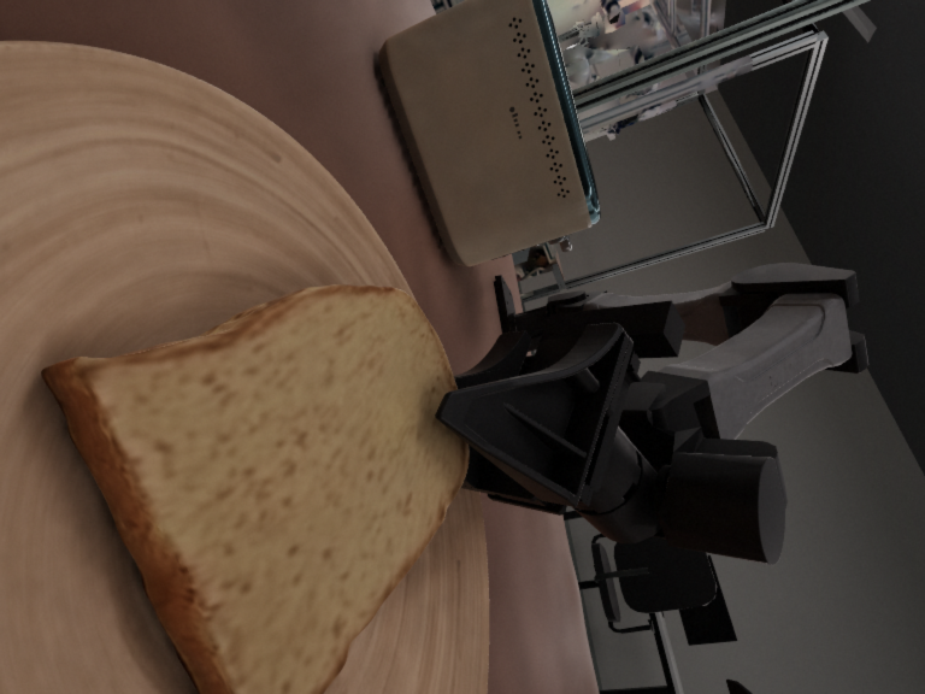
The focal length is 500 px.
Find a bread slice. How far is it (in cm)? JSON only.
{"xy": [323, 494], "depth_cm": 15.9}
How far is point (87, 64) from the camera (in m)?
0.126
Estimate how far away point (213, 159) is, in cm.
17.6
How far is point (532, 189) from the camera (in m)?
0.505
